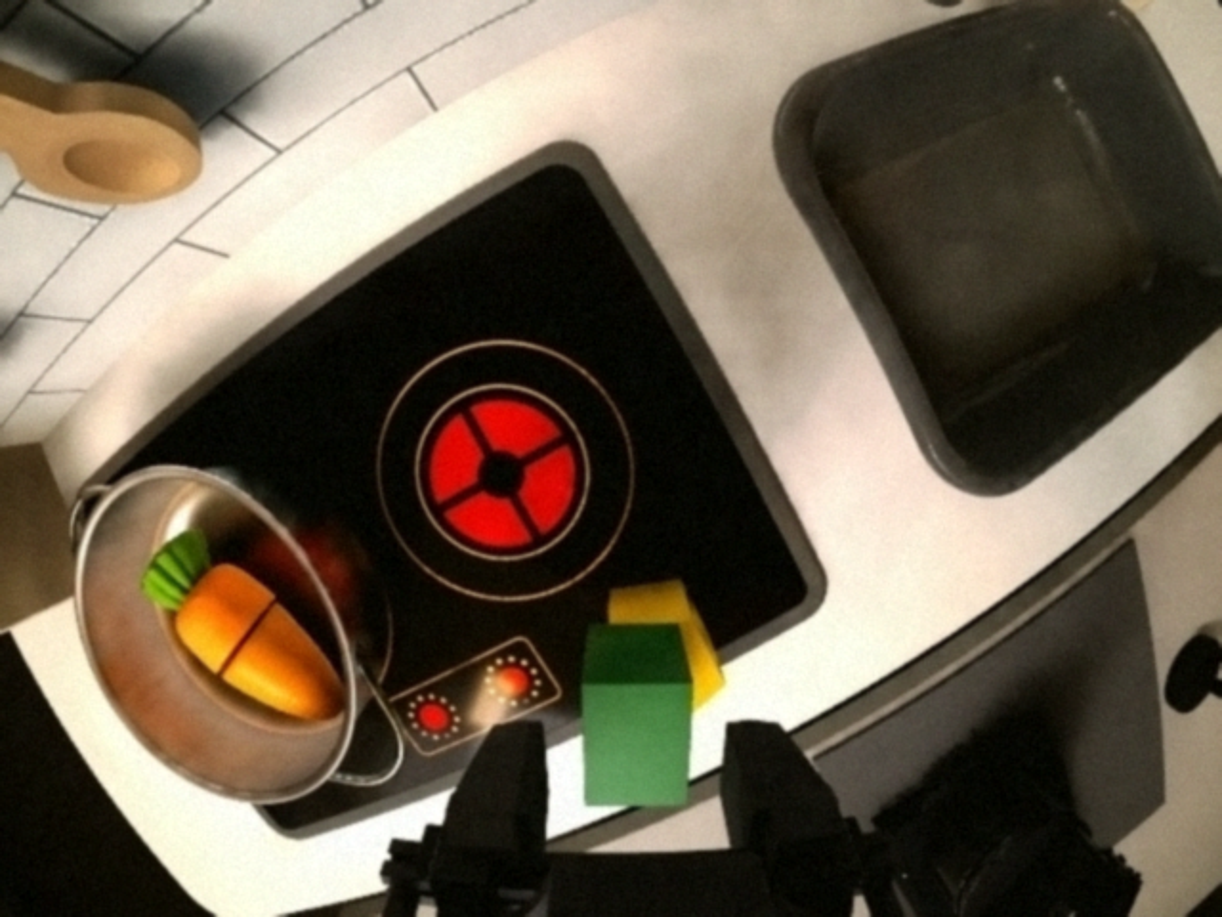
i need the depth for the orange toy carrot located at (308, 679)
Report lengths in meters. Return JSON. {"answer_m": 0.198}
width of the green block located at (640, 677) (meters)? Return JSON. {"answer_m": 0.026}
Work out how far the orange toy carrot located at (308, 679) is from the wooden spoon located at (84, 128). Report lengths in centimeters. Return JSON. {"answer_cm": 18.4}
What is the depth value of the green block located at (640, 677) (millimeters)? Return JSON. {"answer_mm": 144}
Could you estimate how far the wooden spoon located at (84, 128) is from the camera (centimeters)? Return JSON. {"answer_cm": 8.0}
